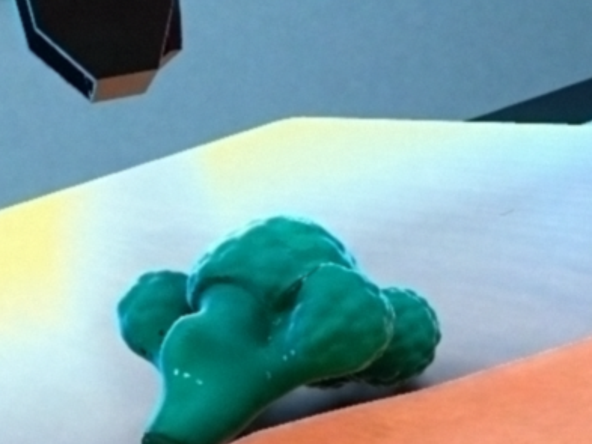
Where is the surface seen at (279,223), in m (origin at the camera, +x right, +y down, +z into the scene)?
(-0.003, 0.000, 0.304)

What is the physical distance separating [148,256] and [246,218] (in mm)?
34

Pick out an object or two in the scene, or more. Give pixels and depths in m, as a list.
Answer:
- green toy broccoli (214, 372): 0.293 m

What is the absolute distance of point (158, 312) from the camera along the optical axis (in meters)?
0.306

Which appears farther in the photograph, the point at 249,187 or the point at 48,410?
the point at 249,187

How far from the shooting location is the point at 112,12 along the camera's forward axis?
0.469 feet

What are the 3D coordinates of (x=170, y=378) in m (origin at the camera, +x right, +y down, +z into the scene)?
(-0.021, 0.026, 0.293)

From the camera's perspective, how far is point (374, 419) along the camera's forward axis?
0.288 metres

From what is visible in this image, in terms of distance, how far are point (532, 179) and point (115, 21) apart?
326mm

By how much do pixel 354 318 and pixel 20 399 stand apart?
0.340 ft

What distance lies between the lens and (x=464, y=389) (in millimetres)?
295

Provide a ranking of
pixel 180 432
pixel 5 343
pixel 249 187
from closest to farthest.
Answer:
pixel 180 432, pixel 5 343, pixel 249 187

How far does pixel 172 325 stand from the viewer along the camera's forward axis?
0.981 feet

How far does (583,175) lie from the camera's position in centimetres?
45.1

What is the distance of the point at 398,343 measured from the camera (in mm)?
306

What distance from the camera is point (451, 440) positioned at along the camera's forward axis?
0.276 meters

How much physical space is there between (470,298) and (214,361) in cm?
8.5

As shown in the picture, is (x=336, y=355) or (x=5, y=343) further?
(x=5, y=343)
